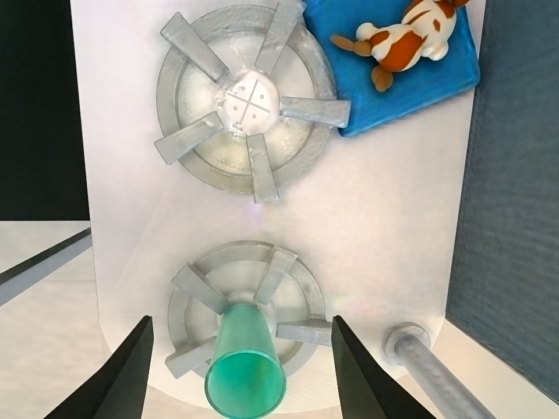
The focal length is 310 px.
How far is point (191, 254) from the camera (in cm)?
25.1
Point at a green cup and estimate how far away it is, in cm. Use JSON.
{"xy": [244, 355], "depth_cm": 23.5}
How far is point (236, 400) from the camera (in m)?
0.197
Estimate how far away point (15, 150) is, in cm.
70.6
